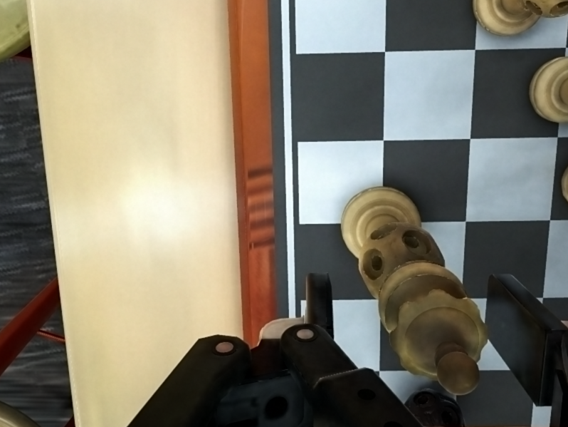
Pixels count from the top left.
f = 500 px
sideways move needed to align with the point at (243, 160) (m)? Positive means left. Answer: +0.062
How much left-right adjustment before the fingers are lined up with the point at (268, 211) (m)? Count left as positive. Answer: +0.051
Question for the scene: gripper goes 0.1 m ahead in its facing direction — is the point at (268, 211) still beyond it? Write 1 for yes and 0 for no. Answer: 0
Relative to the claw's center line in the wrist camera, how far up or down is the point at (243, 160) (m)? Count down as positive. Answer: -0.031
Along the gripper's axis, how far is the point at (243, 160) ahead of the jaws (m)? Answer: 0.077
